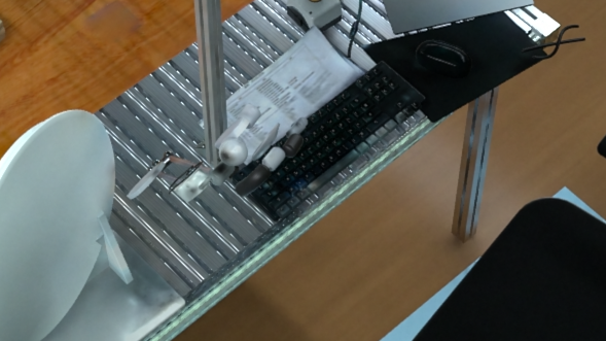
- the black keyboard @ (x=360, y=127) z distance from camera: 312cm.
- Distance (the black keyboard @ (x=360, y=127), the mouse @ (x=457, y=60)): 22cm.
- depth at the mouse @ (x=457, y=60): 318cm.
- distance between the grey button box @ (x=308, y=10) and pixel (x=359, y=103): 21cm.
